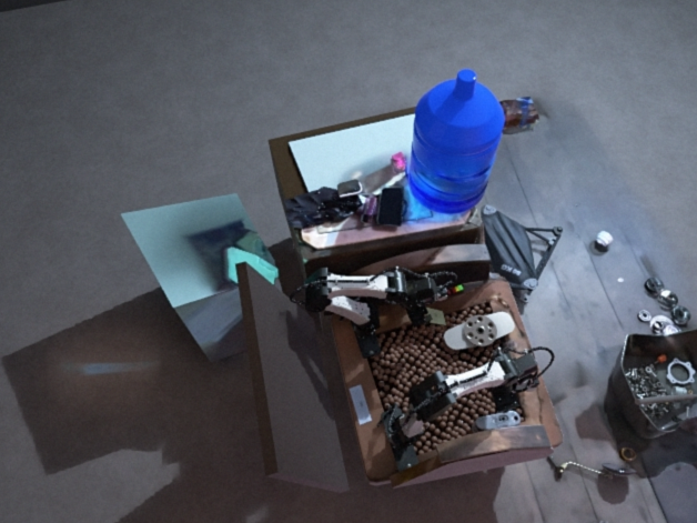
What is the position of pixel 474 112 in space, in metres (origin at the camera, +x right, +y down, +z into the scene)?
(0.362, -0.427, 1.645)

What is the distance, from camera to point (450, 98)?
5.449 ft

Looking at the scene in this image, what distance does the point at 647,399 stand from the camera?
2148mm

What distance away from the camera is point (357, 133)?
2.155m

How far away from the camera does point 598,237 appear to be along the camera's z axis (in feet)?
8.721

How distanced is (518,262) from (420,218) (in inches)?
30.16

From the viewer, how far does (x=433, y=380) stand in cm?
147.7

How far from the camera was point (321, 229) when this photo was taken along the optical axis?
194.8cm

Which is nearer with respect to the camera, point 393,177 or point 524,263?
point 393,177

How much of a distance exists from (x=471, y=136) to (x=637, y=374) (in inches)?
54.78

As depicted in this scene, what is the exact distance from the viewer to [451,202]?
1888mm

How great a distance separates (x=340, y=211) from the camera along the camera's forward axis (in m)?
1.935

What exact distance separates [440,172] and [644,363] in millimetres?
1359

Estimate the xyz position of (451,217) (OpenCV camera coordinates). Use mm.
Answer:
(354, -153, 1965)

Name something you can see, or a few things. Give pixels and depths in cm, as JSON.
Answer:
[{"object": "blue water jug", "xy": [437, 170], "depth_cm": 177.0}, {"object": "dark crumpled bag", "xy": [306, 217], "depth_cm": 195.9}, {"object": "folding stool", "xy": [503, 231], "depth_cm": 259.1}, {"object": "black rectangular slab", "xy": [394, 218], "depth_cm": 194.0}]

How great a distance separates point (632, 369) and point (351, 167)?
146.6cm

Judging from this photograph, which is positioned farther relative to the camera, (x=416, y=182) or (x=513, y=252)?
(x=513, y=252)

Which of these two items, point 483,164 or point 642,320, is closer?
point 483,164
